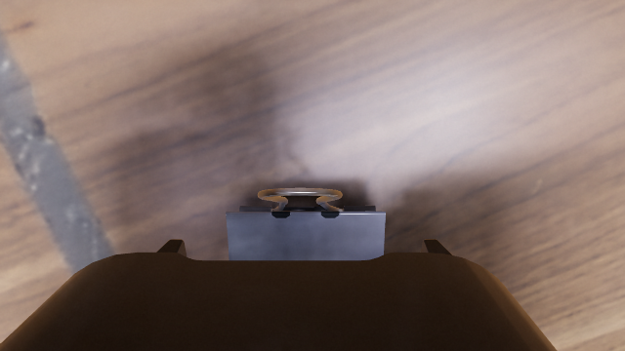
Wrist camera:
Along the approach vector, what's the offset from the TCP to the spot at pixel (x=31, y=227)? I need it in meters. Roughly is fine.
Approximately 0.03 m.

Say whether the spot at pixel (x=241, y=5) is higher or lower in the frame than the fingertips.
In the frame, the spot at pixel (x=241, y=5) appears higher than the fingertips.

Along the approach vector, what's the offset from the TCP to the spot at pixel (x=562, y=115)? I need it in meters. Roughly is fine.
Approximately 0.05 m.

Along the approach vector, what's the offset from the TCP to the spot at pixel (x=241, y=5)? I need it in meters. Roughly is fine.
Approximately 0.06 m.

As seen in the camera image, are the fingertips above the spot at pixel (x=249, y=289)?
Yes.

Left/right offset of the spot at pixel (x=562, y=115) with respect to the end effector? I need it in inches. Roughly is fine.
Something like 4 in right.

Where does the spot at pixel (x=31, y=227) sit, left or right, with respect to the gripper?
Left, that's it.

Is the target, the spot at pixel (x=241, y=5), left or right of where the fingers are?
Left, that's it.

